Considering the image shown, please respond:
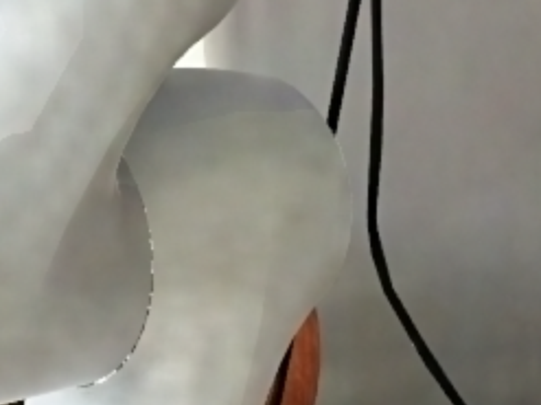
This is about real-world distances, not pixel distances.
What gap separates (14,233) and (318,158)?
16.0cm

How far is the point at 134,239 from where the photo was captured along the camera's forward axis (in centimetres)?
200.3

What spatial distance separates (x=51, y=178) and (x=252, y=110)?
12.8cm

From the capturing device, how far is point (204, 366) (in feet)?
6.685

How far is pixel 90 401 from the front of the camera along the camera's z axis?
2.063 meters

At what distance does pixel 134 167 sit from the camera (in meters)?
2.013

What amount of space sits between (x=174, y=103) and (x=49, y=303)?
0.109m

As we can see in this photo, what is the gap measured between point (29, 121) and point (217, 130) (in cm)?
11.1

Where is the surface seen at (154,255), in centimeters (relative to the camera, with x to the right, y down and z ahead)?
(-4.2, 1.9, 201.1)

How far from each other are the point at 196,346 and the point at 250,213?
0.053 metres

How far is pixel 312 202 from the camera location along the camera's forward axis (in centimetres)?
206.7

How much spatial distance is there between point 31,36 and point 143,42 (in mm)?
40

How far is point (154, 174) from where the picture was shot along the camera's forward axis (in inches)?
79.42

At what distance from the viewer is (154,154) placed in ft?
6.633

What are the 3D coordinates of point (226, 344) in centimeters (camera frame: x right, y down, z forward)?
(-1.6, 5.3, 204.0)

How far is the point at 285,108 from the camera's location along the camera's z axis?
2.078m

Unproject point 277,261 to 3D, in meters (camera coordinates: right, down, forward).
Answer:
(0.002, 0.022, 2.052)

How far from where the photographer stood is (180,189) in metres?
2.022
